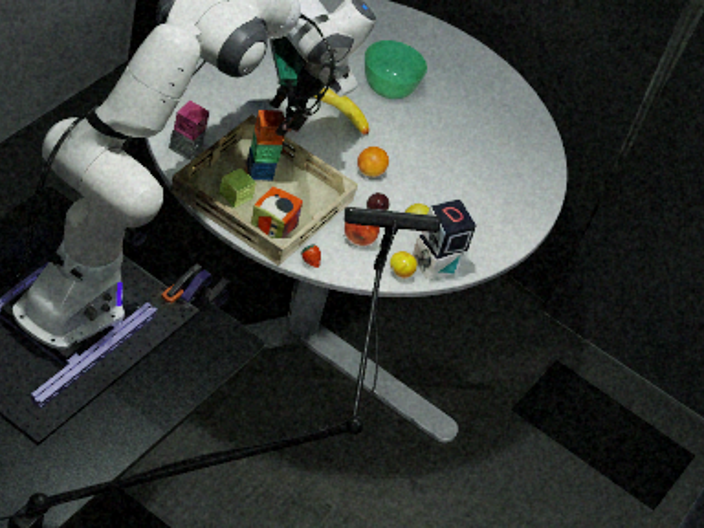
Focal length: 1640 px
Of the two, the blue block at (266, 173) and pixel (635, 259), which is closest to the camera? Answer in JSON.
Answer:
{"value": "blue block at (266, 173)"}
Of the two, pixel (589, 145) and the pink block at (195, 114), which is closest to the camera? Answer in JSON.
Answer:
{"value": "pink block at (195, 114)"}
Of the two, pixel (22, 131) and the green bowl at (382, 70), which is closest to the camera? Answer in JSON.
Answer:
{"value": "green bowl at (382, 70)"}
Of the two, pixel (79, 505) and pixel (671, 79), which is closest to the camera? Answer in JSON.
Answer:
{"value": "pixel (79, 505)"}
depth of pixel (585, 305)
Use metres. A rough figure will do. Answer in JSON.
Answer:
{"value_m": 4.4}
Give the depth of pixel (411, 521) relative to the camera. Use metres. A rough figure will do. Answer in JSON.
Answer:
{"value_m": 4.0}
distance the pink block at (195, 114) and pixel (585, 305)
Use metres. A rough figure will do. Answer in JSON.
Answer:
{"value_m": 1.4}
